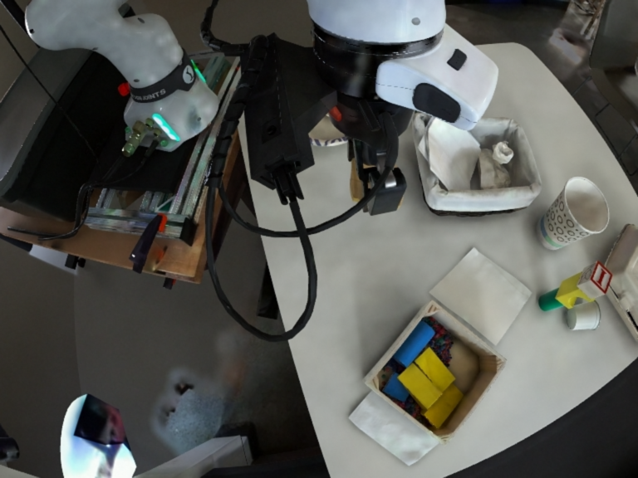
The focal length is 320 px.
Find out if the napkin located at 477,290 is farther than 0.9 m from the camera
Write 1 for yes and 0 for no. Answer: 0
Tell me whether the crumpled paper located at 494,171 is closer to the camera than the yellow block located at 426,394. Write 1 for yes and 0 for no. Answer: 0
What's the z-distance of the wooden box located at 467,353 from the camera? Answer: 0.397 m
Distance to pixel 602,65 exceeds distance to the patterned paper cup located at 566,215 by how much? Answer: 0.559 m
Give me the depth of pixel 298,468. Answer: 0.593 m
I'm trying to tell which is farther from the camera, pixel 585,432 or pixel 451,194. Answer: Pixel 585,432
Out of pixel 409,212 and pixel 401,15, which is closer in? Answer: Pixel 401,15
